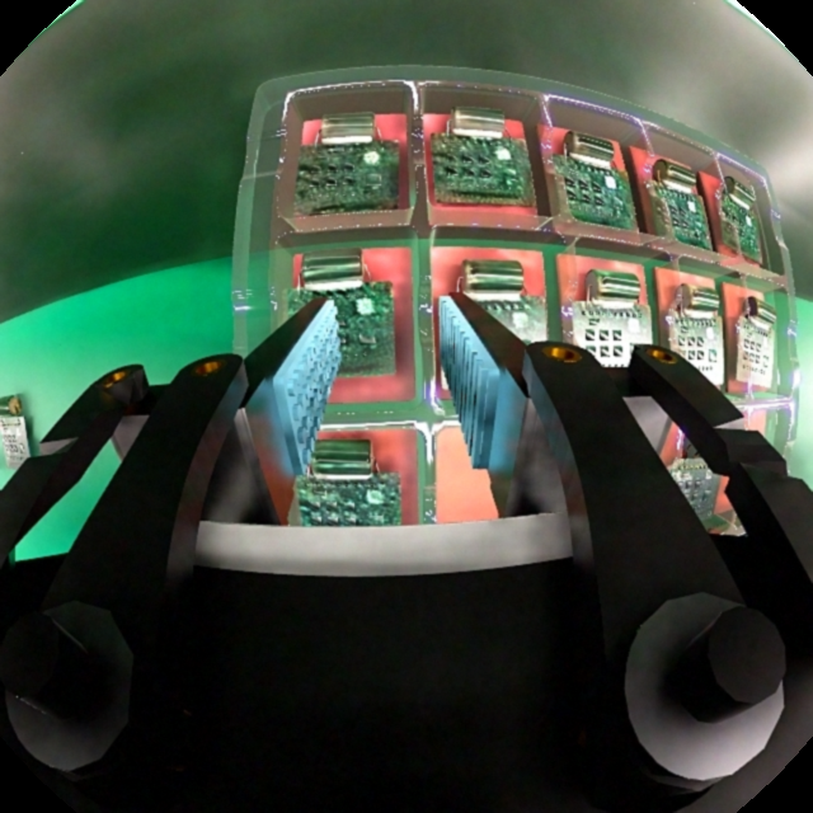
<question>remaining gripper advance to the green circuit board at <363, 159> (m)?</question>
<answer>0.080 m</answer>
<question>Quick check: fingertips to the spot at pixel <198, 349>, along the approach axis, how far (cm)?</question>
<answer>5.3 cm</answer>
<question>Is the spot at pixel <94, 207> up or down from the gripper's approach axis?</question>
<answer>Up</answer>
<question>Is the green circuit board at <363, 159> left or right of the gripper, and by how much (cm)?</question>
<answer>Left 1.3 cm</answer>
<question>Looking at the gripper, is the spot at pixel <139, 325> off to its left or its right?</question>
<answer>Left</answer>
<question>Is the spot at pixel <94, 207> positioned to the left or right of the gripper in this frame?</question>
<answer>Left</answer>
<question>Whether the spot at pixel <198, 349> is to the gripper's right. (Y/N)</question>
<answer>N</answer>
